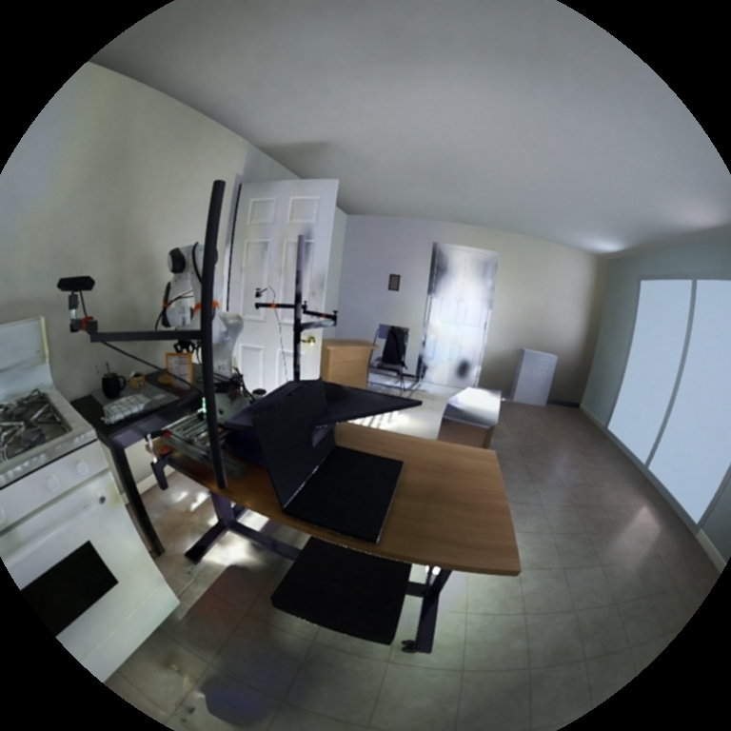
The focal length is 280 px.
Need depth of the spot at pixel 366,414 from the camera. Maybe 95.0 cm.
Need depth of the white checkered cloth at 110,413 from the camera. Maybe 81.7 cm.
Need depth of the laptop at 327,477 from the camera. Maybe 78.6 cm.
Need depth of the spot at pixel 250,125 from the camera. Maybe 136.4 cm.
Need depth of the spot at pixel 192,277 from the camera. Maybe 85.1 cm.
